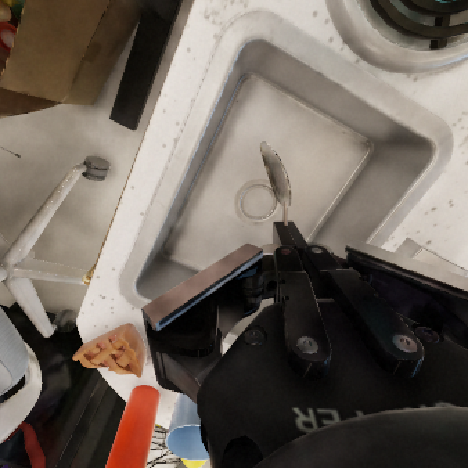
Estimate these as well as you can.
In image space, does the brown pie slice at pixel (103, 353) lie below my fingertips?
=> yes
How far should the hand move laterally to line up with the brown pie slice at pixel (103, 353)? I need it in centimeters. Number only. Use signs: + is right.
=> -15.2
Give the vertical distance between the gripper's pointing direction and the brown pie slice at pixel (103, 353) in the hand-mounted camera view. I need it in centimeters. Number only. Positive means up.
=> -13.9
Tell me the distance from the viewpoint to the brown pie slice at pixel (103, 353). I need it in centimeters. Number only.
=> 24.2
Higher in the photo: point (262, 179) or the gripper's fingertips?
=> point (262, 179)
